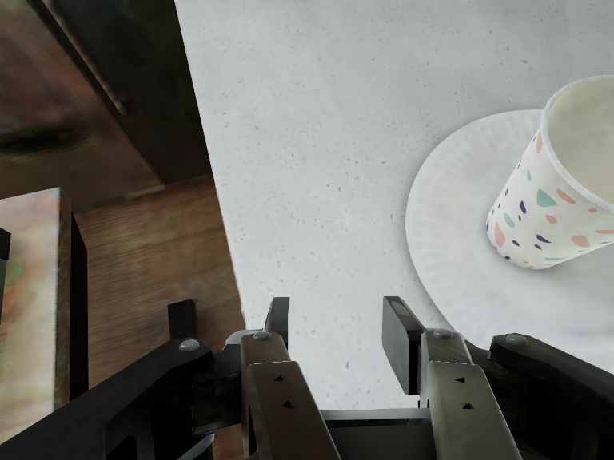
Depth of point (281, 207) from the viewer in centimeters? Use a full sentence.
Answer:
The scene depth at point (281, 207) is 30.9 centimeters.
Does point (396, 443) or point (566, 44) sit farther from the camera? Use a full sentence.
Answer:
Out of point (396, 443) and point (566, 44), the one further from the camera is point (566, 44).
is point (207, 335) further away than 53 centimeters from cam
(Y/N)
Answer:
Y
